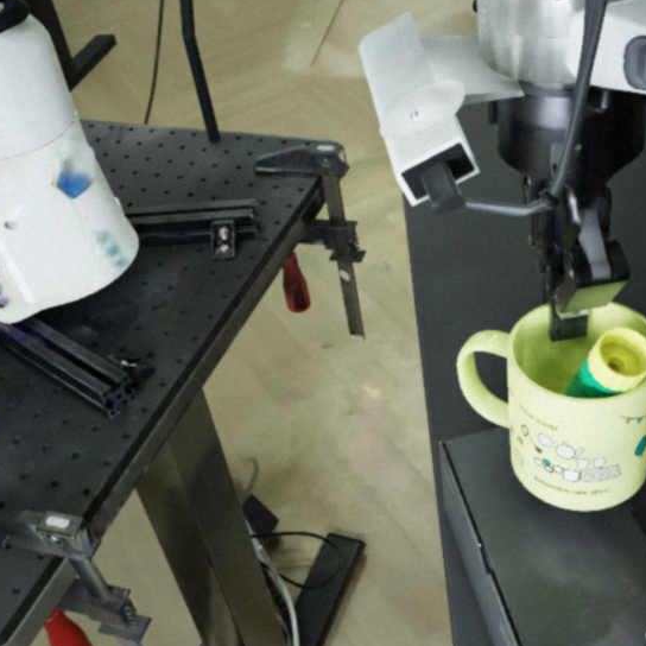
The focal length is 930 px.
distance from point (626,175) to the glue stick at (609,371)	22in
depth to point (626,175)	38in
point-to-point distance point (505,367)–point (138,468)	13in
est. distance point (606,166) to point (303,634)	44in
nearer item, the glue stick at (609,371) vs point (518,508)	the glue stick at (609,371)
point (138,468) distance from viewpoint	30in
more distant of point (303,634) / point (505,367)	point (303,634)
